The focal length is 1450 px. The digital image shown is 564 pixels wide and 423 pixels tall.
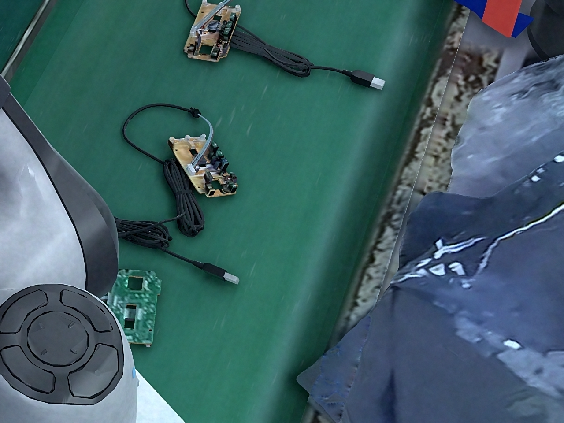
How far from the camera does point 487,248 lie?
4.362 feet

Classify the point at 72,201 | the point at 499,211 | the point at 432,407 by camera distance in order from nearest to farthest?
1. the point at 72,201
2. the point at 432,407
3. the point at 499,211

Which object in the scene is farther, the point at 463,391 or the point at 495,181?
the point at 495,181

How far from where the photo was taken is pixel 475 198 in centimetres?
136.6

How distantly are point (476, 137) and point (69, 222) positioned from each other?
26.21 inches

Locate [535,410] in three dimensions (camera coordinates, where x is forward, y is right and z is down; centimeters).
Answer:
(124.3, 21.8, 17.1)

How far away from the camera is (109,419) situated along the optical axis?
74.6 centimetres

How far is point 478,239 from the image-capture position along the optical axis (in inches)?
52.59

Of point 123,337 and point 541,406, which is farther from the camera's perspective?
point 541,406

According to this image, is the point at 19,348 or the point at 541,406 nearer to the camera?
the point at 19,348

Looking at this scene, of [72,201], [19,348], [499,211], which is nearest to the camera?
[19,348]

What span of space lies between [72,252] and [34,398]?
13.1 centimetres

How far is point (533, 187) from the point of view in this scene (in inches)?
53.78

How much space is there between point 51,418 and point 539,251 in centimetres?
69.8

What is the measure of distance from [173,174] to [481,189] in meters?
0.29

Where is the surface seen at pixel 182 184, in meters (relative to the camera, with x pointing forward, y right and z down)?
(1.355, -0.093, -0.025)

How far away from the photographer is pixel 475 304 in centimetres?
129.5

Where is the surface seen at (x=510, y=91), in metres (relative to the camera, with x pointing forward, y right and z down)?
(1.455, 0.229, -0.121)

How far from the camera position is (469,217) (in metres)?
1.35

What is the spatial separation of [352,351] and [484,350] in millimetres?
118

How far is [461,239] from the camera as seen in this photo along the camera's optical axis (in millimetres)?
1336

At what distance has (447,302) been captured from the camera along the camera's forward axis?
4.251 feet

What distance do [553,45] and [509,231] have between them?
26.9 centimetres
